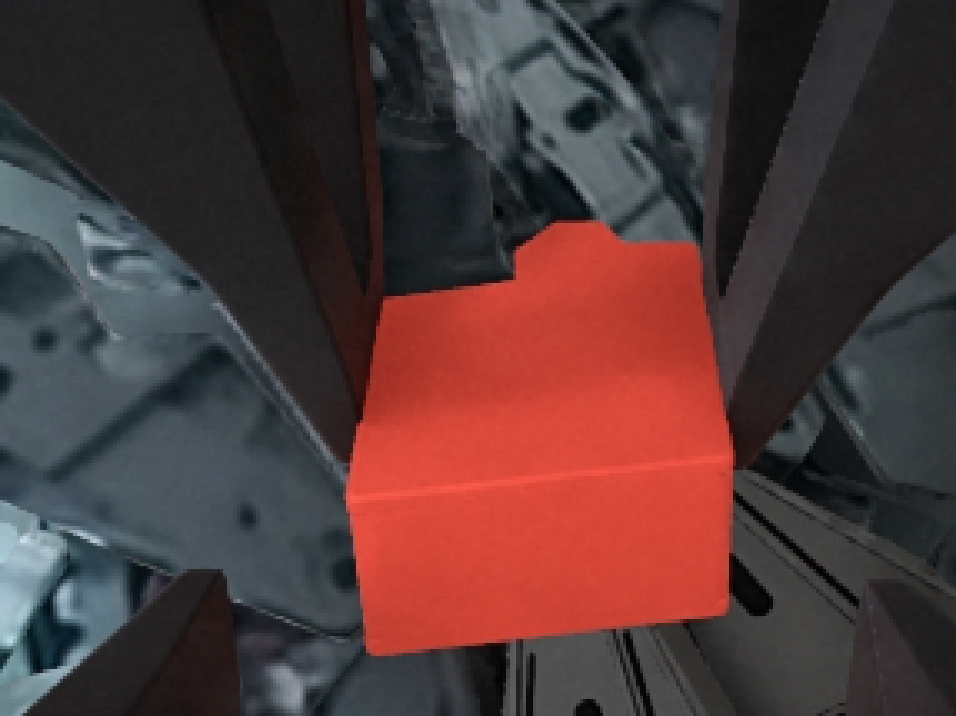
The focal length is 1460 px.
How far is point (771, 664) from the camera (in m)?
0.209
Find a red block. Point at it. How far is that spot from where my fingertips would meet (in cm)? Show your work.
Where the fingertips would meet: at (539, 638), depth ≈ 11.0 cm
Red block: at (504, 497), depth ≈ 11.0 cm
Forward = object depth − fingertip depth = 11.0 − 11.0 = 0.0 cm
Right of the fingertips ≈ -0.3 cm
Down from the fingertips ≈ -1.1 cm
Total distance = √(forward² + right² + down²) = √(0.0² + (-0.3)² + (-1.1)²) = 1.1 cm
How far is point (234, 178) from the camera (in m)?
0.086
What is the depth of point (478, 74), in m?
0.255
